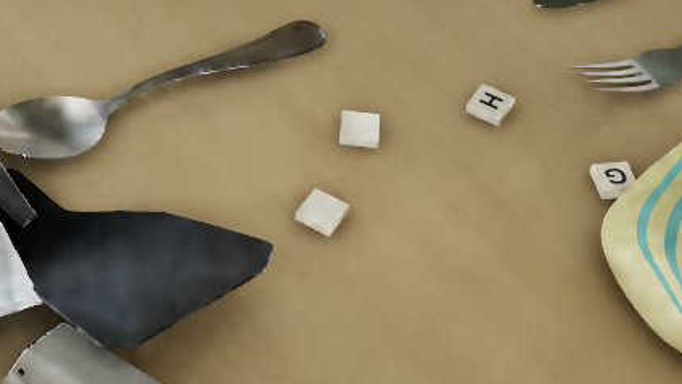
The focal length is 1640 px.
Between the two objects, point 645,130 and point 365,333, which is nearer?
point 365,333

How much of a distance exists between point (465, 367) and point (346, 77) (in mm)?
185

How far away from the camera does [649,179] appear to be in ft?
2.56

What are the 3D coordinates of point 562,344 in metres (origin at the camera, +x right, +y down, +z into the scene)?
(0.099, 0.068, 0.740)

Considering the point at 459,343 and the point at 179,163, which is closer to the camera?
the point at 459,343

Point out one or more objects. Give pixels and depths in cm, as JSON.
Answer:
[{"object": "fork", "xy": [647, 66], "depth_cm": 86.8}, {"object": "black spatula", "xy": [131, 293], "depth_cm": 68.5}, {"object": "spoon", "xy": [39, 132], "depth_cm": 78.3}]

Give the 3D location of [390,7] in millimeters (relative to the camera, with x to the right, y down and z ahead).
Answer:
(26, -99, 881)

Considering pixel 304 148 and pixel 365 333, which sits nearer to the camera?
pixel 365 333

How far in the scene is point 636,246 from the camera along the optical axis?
2.442ft

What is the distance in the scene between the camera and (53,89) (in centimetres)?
80.9

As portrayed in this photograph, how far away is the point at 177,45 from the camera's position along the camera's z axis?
84.1cm

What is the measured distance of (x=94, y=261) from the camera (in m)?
0.72

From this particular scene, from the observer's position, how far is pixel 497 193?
79.8cm

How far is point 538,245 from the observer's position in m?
0.78

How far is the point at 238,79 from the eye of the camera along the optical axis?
0.83m

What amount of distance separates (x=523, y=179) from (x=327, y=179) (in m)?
0.10

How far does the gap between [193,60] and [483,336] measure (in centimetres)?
21.5
